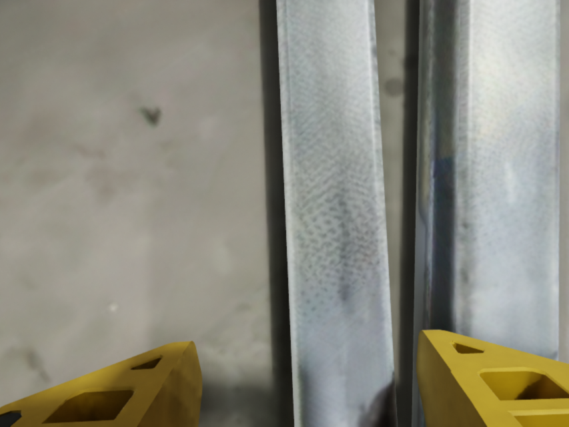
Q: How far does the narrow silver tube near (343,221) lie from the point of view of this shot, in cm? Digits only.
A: 9.7
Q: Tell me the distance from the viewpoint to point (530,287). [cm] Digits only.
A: 9.2
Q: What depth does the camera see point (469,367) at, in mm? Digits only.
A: 71
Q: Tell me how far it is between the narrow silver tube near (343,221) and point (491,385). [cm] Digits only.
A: 4.4
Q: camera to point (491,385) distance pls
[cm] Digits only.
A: 7.1
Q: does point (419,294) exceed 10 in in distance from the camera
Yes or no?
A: no
